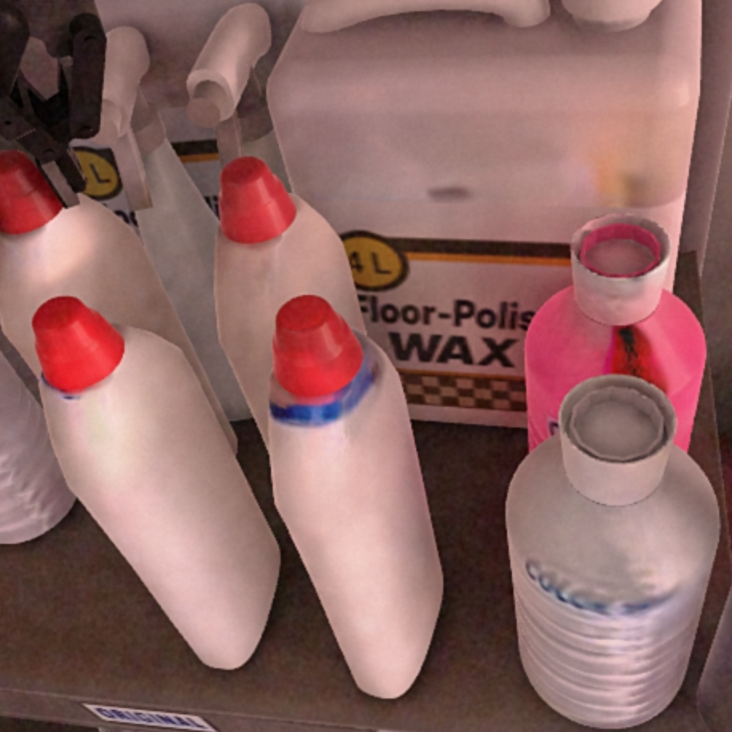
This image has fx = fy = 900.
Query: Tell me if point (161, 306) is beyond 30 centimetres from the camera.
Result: Yep.
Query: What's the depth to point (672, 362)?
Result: 41.6 centimetres.
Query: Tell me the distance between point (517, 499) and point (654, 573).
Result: 6.3 centimetres.
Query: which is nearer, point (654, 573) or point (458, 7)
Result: Point (654, 573).
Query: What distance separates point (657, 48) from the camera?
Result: 38.7 centimetres.
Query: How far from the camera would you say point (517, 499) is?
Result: 38.6 centimetres.
